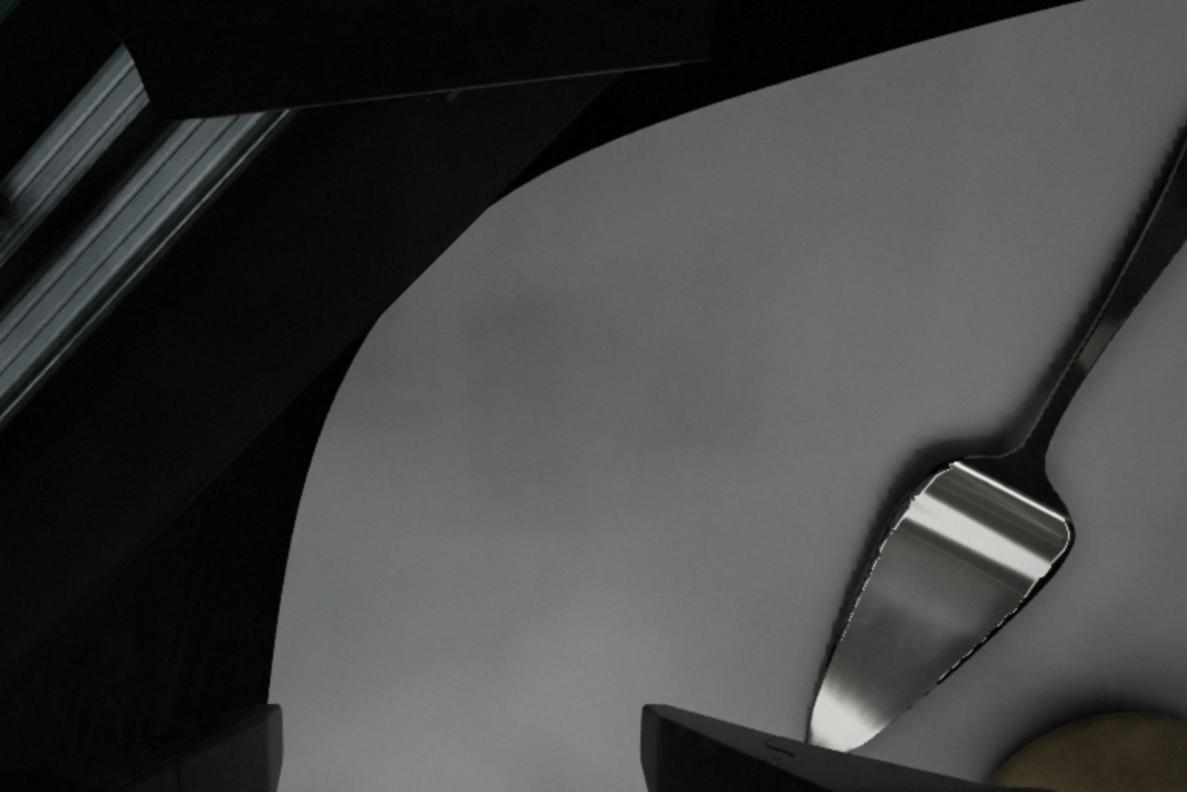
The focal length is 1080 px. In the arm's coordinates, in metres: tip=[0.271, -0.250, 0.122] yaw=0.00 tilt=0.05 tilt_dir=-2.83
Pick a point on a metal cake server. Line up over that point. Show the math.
Metal cake server: at (1008, 530)
Spot straight below the gripper: (475, 480)
Gap right in the picture ≈ 0.153 m
Gap up in the picture ≈ -0.009 m
Picture right, in the arm's axes = (cos(yaw), sin(yaw)) = (cos(0.00), sin(0.00)) = (1.000, 0.000)
Picture up, in the arm's axes = (-sin(yaw), cos(yaw)) = (0.000, 1.000)
Move = gap right × picture right + gap up × picture up = 0.153 × (1.000, 0.000) + (-0.009) × (0.000, 1.000) = (0.153, -0.009) m
Goal = tip + move = (0.271, -0.250) + (0.153, -0.009) = (0.424, -0.259) m
Distance to move = √(0.153² + (-0.009)²) = 0.153 m
Lined up to begin with (within 0.02 m)? 0.153 ≥ 0.02, so no
